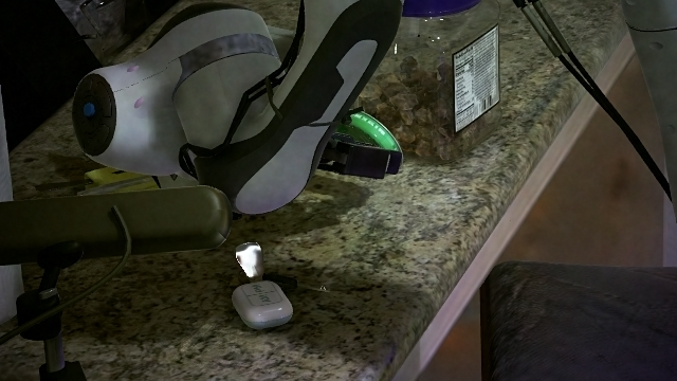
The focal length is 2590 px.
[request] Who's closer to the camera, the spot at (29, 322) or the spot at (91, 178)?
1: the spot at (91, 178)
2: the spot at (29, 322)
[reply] 2
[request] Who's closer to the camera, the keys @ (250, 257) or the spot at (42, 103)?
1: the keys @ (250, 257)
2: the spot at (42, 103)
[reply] 1
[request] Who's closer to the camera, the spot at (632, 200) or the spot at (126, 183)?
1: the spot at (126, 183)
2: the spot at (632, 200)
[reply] 1
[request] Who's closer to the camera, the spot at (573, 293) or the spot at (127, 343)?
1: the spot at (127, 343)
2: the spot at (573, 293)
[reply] 1
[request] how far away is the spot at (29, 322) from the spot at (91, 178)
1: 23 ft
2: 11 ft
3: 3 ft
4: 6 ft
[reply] 3
